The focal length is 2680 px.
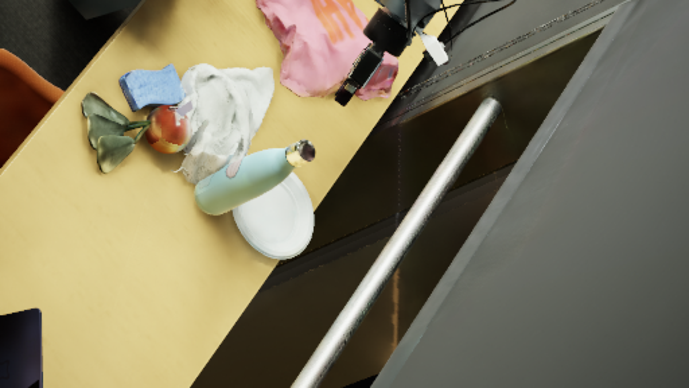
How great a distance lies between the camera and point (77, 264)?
13.805 feet

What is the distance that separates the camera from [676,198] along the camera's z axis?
11.779 ft

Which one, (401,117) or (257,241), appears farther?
(401,117)

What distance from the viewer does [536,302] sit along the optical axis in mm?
3645

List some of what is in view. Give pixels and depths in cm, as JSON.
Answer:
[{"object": "light blue bottle", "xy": [240, 179], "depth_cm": 430.0}, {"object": "white cloth", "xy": [232, 111], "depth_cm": 441.9}]

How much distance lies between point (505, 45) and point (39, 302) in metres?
0.993

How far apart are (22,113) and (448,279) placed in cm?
89.3

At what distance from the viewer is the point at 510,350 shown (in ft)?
11.722

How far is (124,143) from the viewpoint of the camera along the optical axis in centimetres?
430.2

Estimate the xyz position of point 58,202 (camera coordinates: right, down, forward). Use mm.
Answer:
(-450, 14, 4219)

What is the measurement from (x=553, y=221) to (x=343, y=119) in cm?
89.2

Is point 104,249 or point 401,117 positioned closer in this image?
point 104,249

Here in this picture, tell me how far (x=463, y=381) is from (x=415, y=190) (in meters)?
1.338

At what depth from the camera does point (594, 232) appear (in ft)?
12.139

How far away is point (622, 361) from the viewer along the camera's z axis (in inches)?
129.86

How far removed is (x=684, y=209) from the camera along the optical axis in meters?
3.542

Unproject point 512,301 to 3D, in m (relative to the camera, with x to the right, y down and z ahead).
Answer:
(0.232, 0.148, 3.710)

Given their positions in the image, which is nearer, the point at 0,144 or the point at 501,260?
the point at 501,260
